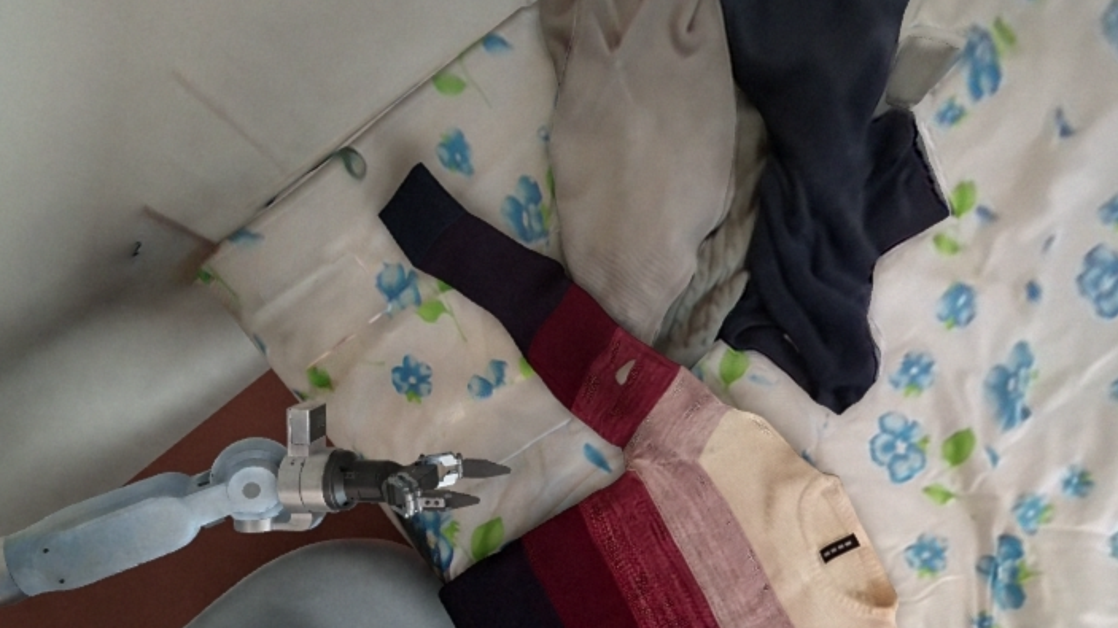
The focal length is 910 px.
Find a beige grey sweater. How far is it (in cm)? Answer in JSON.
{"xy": [638, 140], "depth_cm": 121.2}
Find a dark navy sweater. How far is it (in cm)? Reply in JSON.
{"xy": [888, 189], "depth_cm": 126.6}
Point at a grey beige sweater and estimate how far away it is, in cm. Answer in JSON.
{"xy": [730, 248], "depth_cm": 121.8}
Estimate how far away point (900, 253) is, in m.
1.293
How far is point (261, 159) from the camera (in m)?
1.123
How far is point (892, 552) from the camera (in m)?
1.264
